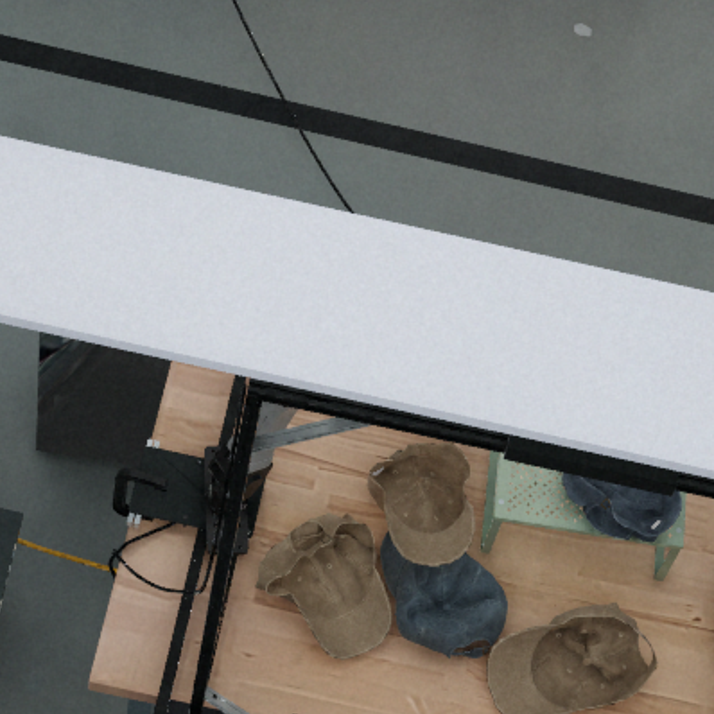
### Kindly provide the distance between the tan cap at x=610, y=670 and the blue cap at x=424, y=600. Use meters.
0.33m

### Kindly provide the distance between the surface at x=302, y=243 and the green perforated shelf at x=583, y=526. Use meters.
1.56m

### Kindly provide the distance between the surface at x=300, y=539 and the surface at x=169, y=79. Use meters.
1.80m

